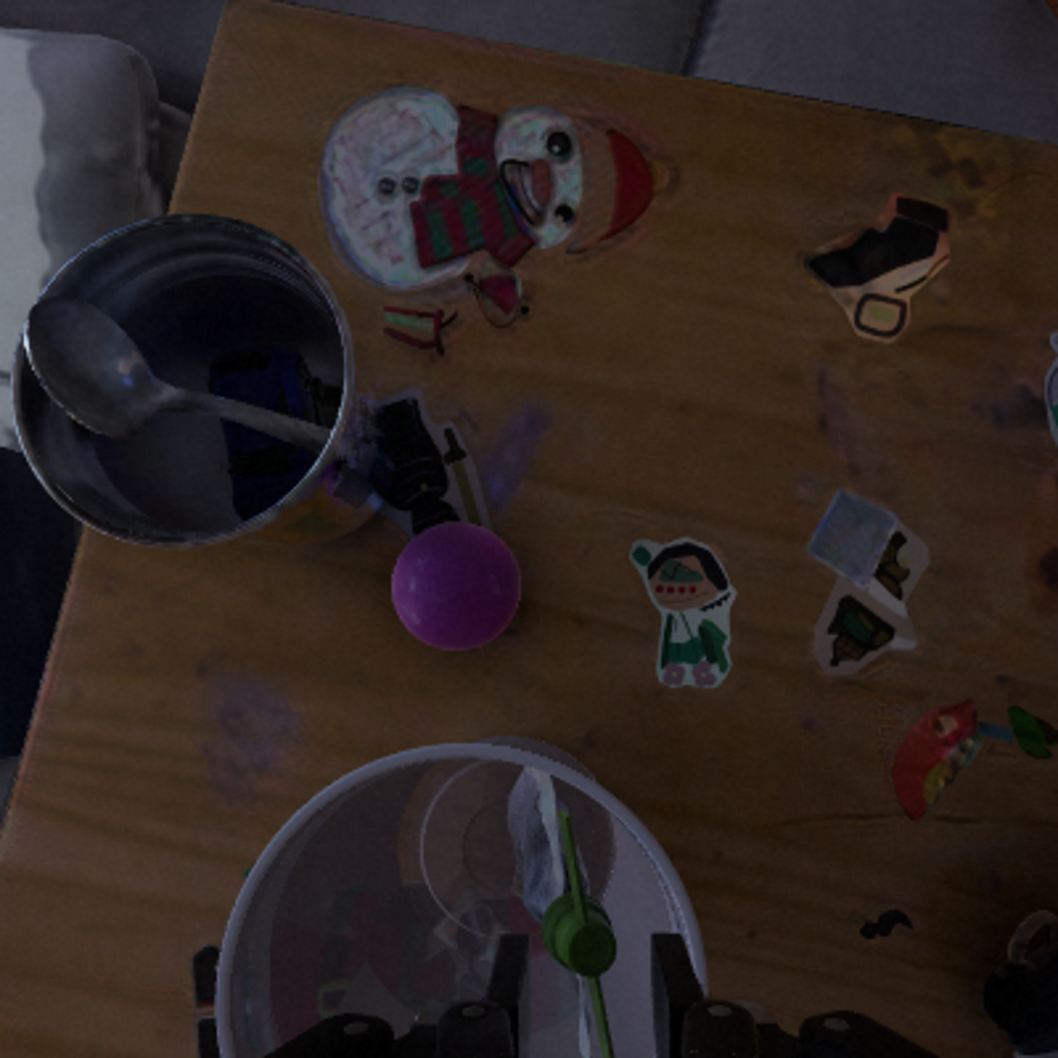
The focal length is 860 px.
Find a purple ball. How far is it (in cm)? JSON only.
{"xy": [469, 580], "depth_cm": 30.6}
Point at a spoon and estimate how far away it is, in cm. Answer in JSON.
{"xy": [107, 368], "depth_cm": 24.1}
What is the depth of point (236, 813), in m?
0.343
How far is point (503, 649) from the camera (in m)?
0.351
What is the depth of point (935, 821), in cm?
34.2
